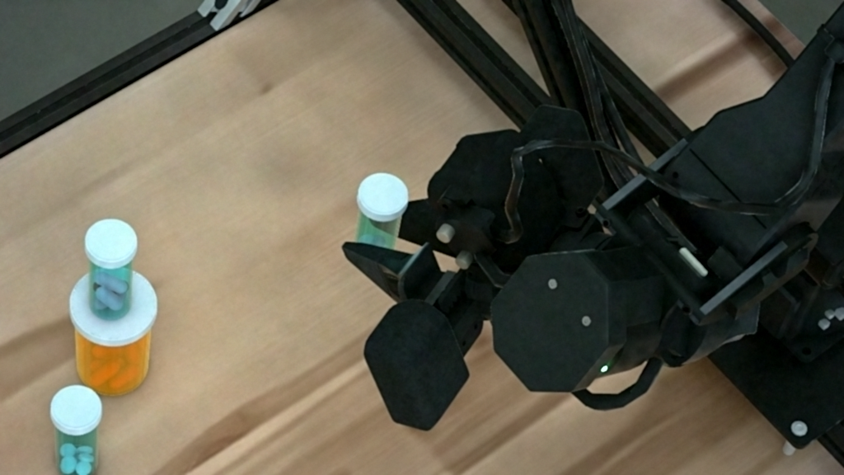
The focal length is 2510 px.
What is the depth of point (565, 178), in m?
1.304
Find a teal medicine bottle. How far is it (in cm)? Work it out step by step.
Pixel: (101, 287)
Opposite edges: (89, 289), (131, 289)
Apparent size = 131 - 89 = 42 px
Real size ≈ 2.2 cm
Depth = focal length * real size / apparent size = 2510 * 2.2 / 42 = 131.5 cm
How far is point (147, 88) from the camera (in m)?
1.477
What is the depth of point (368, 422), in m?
1.372
